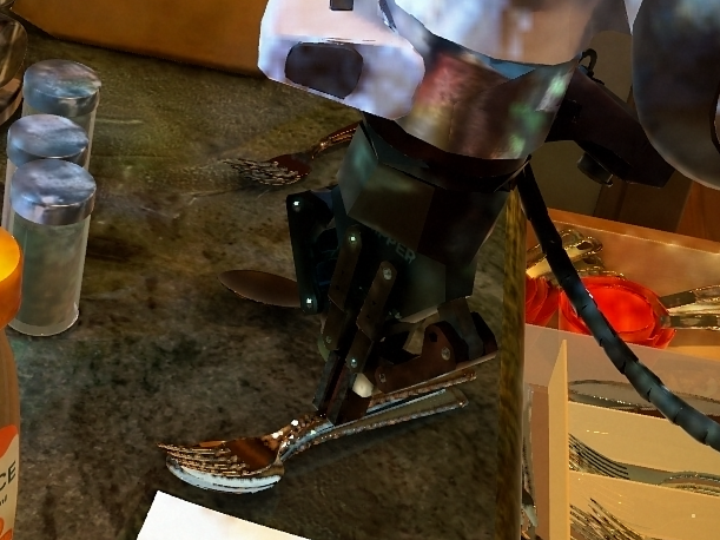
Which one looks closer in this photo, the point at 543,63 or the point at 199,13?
the point at 543,63

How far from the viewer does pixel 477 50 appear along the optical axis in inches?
27.68

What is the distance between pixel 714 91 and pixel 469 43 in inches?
4.73

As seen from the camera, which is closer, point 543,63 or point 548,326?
point 543,63

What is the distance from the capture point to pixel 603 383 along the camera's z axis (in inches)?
49.62

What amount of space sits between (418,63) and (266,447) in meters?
0.221

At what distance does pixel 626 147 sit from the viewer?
777 mm

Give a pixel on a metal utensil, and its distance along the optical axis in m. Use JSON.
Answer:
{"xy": [704, 295], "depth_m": 1.315}

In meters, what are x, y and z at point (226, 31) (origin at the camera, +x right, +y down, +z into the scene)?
(-0.091, -0.162, 1.218)

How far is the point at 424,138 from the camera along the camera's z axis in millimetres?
729

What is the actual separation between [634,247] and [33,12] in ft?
1.549

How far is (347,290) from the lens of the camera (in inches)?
32.14

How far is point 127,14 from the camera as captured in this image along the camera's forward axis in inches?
47.87

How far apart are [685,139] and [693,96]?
20mm

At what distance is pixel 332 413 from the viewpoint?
0.854m

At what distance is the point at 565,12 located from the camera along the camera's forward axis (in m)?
0.704

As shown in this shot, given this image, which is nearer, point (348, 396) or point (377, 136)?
point (377, 136)

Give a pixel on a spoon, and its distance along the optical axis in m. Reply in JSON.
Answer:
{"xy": [418, 409], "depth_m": 0.974}

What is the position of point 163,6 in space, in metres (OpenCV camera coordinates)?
(-0.133, -0.178, 1.210)
